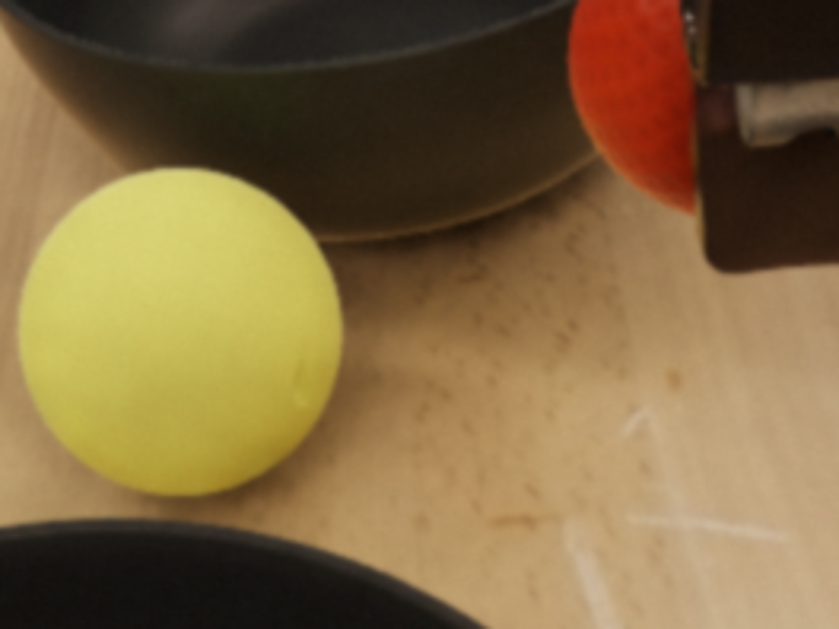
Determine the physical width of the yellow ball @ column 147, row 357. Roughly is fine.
That'd be about 6 centimeters.
